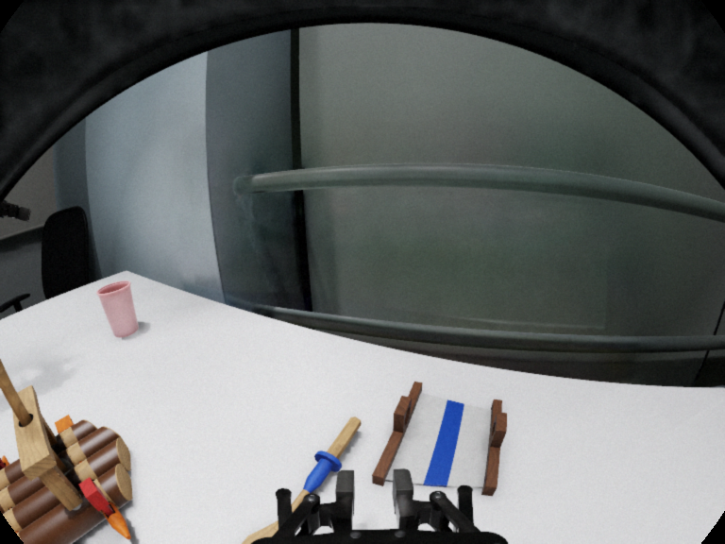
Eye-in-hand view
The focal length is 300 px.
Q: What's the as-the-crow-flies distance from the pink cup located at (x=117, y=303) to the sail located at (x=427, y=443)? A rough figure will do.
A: roughly 19 inches
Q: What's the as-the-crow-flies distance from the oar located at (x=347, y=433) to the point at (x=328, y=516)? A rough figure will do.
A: roughly 5 inches
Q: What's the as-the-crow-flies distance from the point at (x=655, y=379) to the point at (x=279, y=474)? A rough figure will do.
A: roughly 56 inches
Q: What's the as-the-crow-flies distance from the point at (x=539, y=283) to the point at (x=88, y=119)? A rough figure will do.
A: roughly 75 inches
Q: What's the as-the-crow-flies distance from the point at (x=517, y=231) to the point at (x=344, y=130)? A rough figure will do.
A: roughly 25 inches
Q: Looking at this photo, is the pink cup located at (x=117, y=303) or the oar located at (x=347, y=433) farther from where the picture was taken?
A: the pink cup
